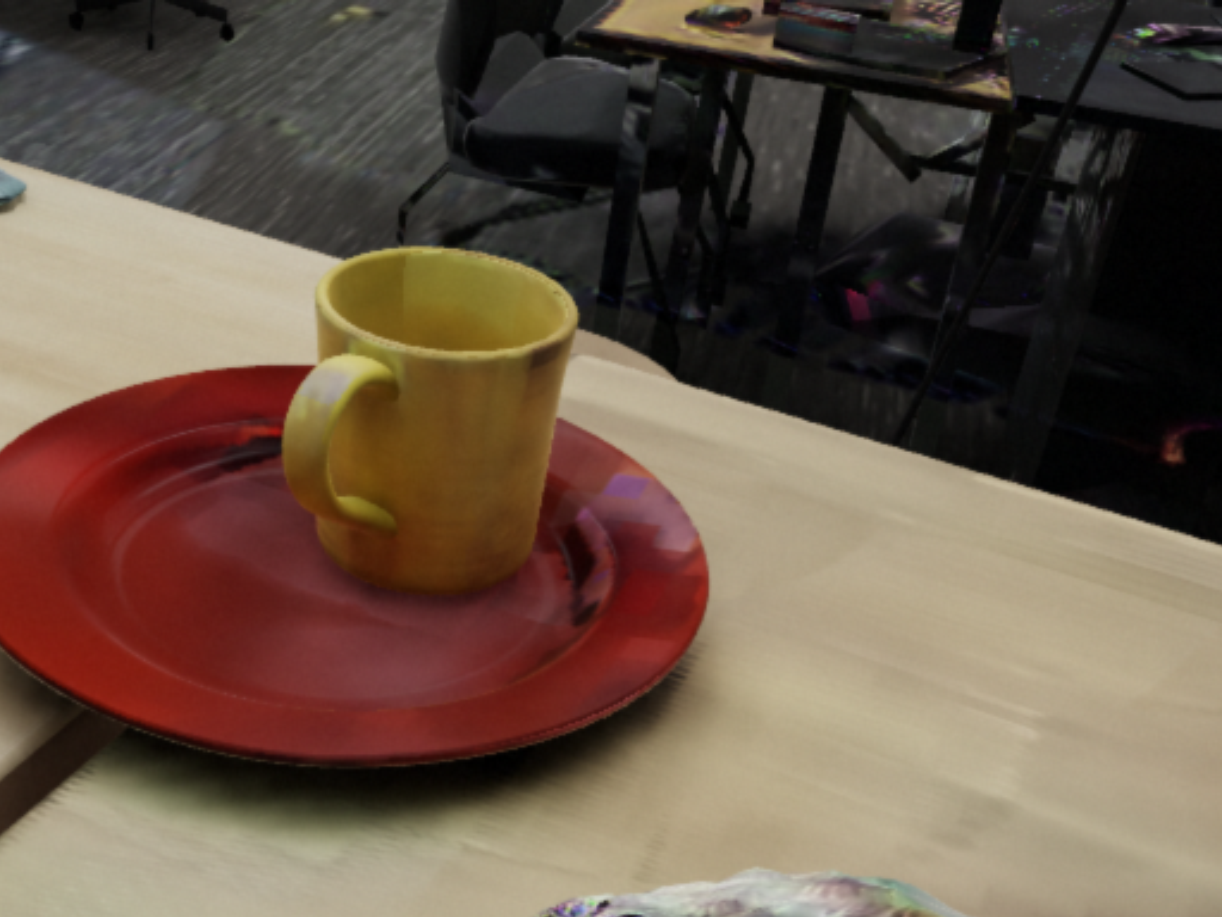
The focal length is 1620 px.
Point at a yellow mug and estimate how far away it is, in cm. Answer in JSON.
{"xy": [471, 392], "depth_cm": 52.7}
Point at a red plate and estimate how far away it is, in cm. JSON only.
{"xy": [220, 571], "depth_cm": 57.4}
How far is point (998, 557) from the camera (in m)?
0.663
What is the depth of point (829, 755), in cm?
53.7
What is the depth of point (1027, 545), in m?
0.674
